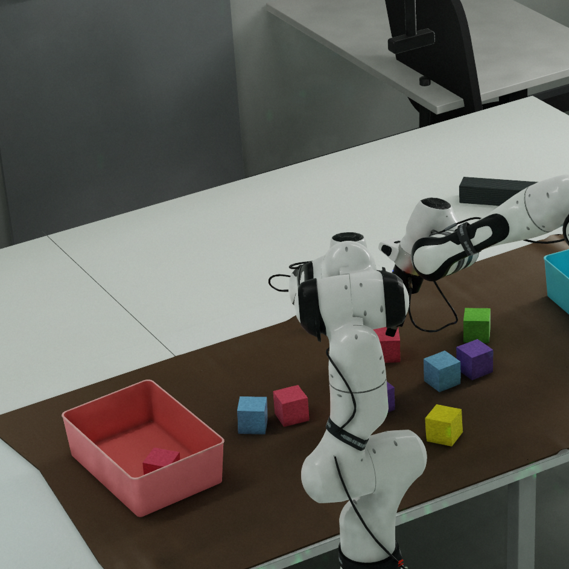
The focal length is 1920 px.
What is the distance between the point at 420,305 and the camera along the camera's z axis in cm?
478.8

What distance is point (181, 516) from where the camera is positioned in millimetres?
4072

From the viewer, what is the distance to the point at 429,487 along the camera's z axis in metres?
4.119

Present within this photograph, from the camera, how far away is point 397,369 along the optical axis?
4.535 m

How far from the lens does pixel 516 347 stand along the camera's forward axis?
4596 mm

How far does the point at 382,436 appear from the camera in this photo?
3758 millimetres

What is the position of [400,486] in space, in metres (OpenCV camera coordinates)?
(0.228, 0.394, 3.753)

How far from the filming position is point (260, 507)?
4.086 m

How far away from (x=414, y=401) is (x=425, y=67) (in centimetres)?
192.2

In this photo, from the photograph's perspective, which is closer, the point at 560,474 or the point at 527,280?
the point at 527,280

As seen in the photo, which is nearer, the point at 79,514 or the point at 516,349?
the point at 79,514

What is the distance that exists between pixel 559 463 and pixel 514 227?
0.530m

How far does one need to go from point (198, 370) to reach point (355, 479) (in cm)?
95.2

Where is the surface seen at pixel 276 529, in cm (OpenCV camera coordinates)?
(-1.6, 51.2, 401.8)

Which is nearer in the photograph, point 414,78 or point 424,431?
point 424,431

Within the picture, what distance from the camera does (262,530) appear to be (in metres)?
4.018

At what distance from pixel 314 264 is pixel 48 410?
88.8 centimetres
